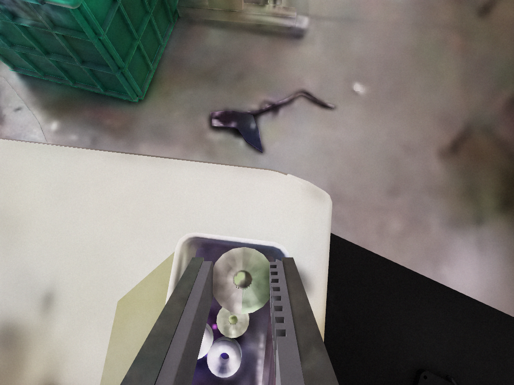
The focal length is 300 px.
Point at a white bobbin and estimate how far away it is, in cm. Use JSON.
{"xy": [233, 346], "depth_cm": 17.7}
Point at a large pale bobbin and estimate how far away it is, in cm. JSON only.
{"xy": [233, 272], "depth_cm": 9.1}
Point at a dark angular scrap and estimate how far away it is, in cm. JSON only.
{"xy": [229, 120], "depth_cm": 101.6}
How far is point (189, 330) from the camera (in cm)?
6.1
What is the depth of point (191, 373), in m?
0.061
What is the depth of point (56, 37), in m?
0.777
